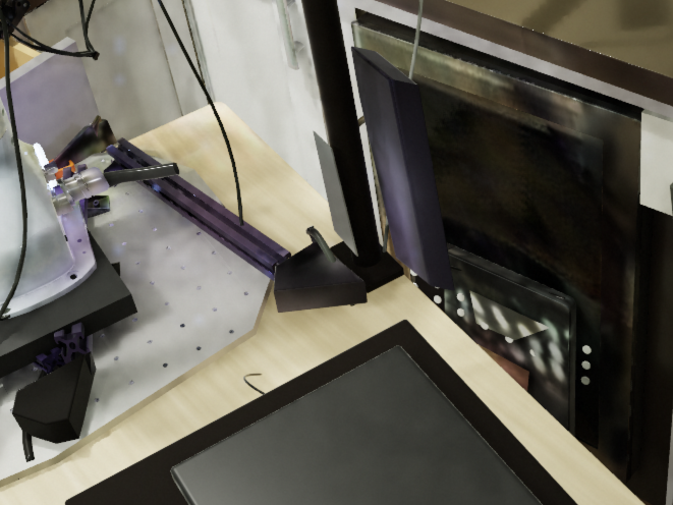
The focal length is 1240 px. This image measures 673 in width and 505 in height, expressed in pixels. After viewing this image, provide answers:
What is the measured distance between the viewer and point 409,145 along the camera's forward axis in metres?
1.21

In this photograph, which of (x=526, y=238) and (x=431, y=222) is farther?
(x=526, y=238)

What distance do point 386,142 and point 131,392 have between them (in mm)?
365

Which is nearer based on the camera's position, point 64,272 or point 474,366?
point 474,366

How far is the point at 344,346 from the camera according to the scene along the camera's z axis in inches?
50.71

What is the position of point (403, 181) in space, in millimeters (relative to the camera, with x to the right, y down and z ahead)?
(68, -72, 1254)

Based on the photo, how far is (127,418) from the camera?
125.9 centimetres

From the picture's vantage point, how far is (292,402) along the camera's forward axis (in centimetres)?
109.5

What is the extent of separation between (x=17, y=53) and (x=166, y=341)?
2.117ft

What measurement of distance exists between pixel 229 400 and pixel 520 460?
34.5 centimetres

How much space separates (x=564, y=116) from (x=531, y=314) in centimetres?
35.6

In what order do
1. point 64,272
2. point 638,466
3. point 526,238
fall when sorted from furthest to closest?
1. point 638,466
2. point 526,238
3. point 64,272

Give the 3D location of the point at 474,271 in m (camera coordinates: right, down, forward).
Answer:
(0.209, 0.028, 1.865)

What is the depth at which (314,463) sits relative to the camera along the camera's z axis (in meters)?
1.04

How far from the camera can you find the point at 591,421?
76.97 inches

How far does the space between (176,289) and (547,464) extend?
18.35 inches

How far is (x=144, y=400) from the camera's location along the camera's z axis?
126.2cm

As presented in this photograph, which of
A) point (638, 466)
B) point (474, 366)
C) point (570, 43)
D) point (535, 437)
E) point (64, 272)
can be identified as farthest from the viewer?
point (638, 466)

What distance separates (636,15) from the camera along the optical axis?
148.2cm

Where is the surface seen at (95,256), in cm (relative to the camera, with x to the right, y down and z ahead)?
(-26.5, 0.4, 136.2)

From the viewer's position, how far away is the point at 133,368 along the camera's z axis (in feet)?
4.25

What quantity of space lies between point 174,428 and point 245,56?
88.8 centimetres

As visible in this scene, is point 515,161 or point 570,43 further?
point 515,161
